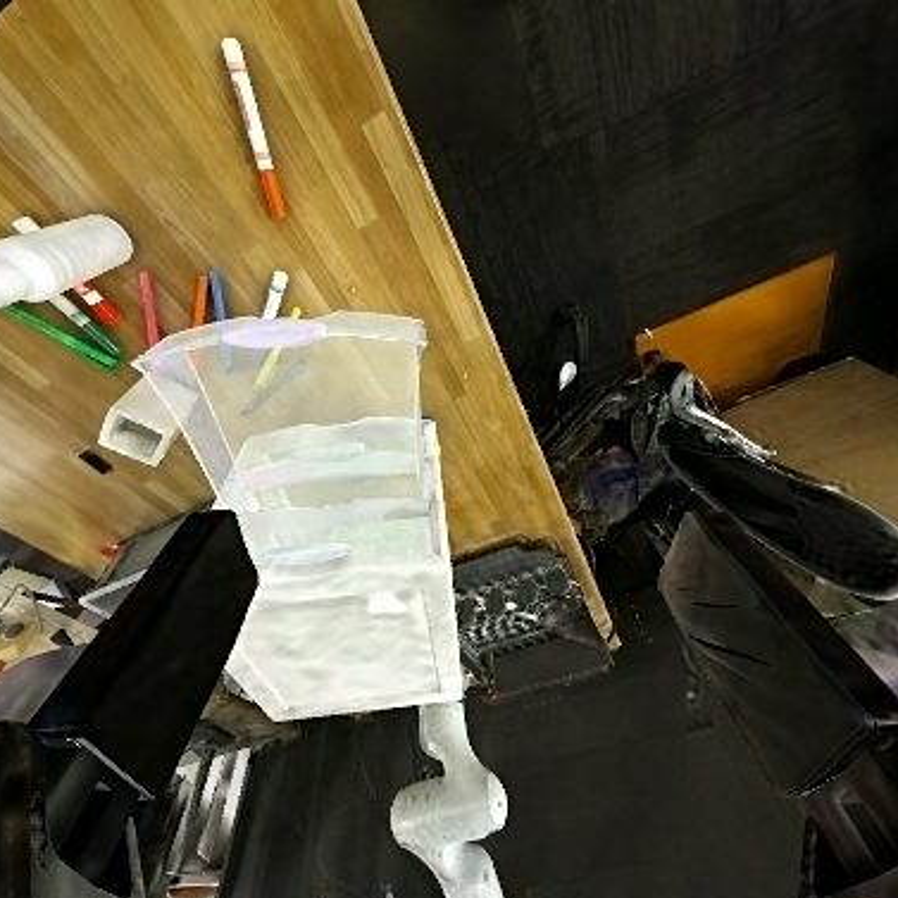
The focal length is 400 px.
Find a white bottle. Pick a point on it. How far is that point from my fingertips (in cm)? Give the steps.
Where the fingertips would meet: at (453, 506), depth ~ 9.1 cm
White bottle: at (89, 253), depth ~ 39.0 cm
Ahead = object depth - fingertip depth = 39.0 - 9.1 = 29.9 cm
Right of the fingertips ~ -34.6 cm
Down from the fingertips ~ -20.9 cm
Total distance = sqrt(ahead**2 + right**2 + down**2) = sqrt(29.9**2 + (-34.6)**2 + (-20.9)**2) = 50.3 cm
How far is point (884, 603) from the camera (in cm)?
112.1
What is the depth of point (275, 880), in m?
1.214
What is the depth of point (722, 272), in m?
1.282
